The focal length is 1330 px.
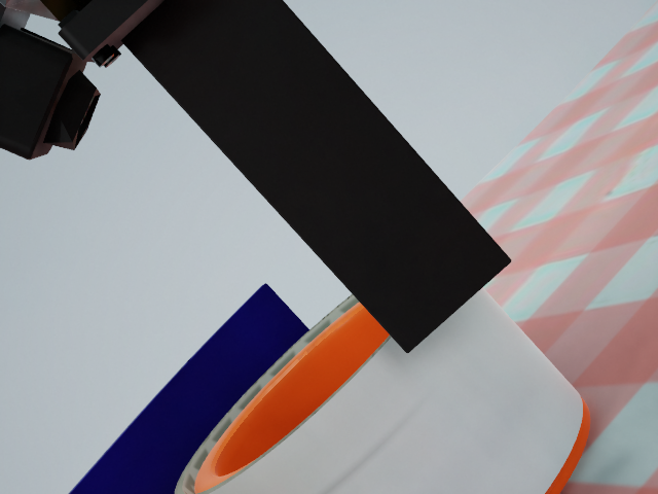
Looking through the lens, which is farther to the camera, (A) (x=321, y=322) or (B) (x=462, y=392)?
(A) (x=321, y=322)

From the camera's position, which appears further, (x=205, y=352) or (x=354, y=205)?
(x=205, y=352)

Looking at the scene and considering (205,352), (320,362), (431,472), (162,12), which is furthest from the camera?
(205,352)

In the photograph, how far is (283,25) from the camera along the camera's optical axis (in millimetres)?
237

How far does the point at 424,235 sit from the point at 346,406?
1.42 inches

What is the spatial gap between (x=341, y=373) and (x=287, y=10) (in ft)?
0.376

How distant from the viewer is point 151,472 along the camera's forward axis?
34.2 cm

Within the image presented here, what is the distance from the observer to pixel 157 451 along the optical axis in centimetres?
34.6

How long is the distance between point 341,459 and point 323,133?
62 millimetres

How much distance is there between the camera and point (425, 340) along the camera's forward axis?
26.0cm

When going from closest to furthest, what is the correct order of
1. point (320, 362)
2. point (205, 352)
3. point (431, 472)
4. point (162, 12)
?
1. point (162, 12)
2. point (431, 472)
3. point (320, 362)
4. point (205, 352)

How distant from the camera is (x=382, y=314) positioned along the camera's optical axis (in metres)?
0.247

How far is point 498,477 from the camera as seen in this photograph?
0.851 ft

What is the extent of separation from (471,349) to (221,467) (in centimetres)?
6.8

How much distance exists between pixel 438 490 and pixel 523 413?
0.082 ft

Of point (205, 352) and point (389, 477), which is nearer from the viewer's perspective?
point (389, 477)

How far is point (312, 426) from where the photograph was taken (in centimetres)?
25.3

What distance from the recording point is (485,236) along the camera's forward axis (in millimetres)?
246

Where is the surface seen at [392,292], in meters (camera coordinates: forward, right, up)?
(0.247, 0.012, -0.008)

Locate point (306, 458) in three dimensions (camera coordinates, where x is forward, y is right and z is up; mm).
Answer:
(254, -4, -40)

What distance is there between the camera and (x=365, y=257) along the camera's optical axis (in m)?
0.245

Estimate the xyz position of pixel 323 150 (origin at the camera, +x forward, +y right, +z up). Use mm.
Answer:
(241, -1, 17)
